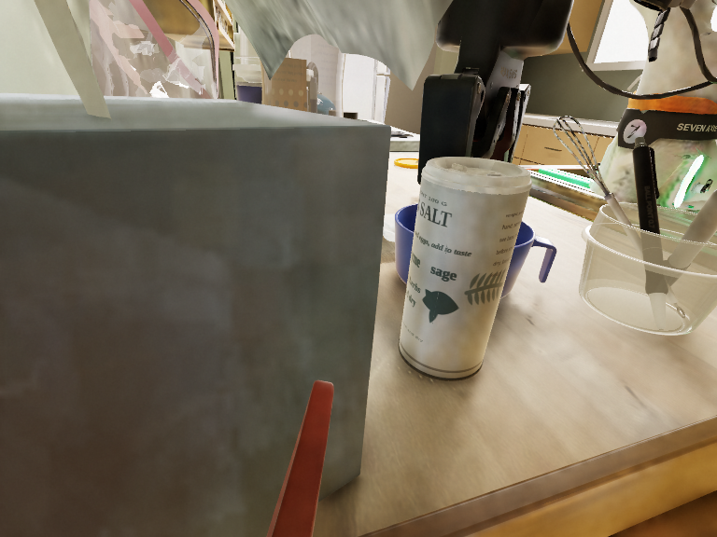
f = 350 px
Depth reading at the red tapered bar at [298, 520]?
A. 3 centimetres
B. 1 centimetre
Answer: A. 3 centimetres
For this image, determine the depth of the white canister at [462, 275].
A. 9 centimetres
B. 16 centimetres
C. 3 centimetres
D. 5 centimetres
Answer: B. 16 centimetres
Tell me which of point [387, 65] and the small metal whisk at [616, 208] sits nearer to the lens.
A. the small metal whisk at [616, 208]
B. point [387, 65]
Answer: B. point [387, 65]
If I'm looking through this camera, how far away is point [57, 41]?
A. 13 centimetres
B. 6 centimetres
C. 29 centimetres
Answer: B. 6 centimetres
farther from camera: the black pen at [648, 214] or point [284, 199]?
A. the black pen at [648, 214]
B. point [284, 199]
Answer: A. the black pen at [648, 214]
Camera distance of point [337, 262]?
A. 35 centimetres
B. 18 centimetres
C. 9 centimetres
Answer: C. 9 centimetres
